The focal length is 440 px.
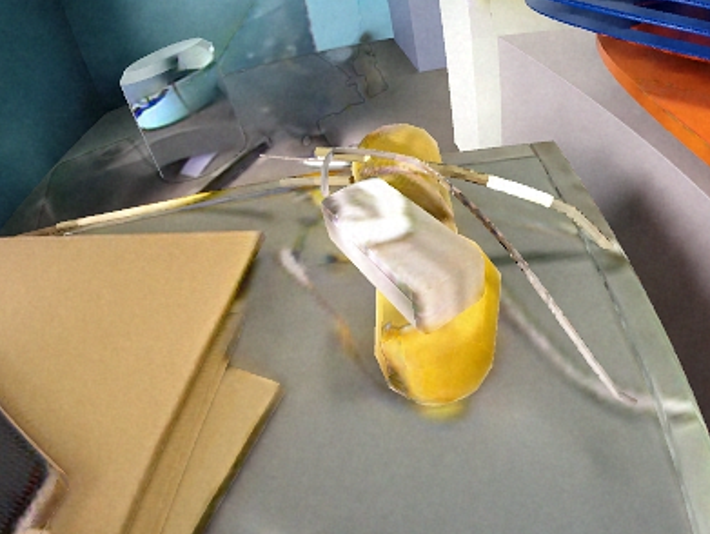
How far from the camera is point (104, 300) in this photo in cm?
24.7

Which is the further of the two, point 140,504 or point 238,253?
point 238,253

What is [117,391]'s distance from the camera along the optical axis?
0.193 m

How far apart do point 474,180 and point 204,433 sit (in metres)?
0.188

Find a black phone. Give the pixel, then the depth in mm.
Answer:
(13, 484), 144 mm

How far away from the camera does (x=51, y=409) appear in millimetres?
189

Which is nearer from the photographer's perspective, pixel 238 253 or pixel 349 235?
pixel 349 235

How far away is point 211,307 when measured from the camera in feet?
0.734

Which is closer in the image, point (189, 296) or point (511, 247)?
point (511, 247)

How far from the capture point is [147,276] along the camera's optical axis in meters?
0.255

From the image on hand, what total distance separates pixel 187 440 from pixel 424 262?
0.129 m

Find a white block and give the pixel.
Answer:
(434, 271)

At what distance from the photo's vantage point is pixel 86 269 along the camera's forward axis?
27.7 centimetres

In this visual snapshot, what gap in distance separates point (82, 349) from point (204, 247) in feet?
0.327

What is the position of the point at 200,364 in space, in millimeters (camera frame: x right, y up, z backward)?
(-76, -48, -204)

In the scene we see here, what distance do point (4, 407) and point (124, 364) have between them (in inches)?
3.75

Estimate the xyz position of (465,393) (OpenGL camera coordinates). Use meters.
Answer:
(0.045, -0.052, -0.172)

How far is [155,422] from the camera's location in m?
0.176

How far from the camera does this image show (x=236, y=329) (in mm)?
220
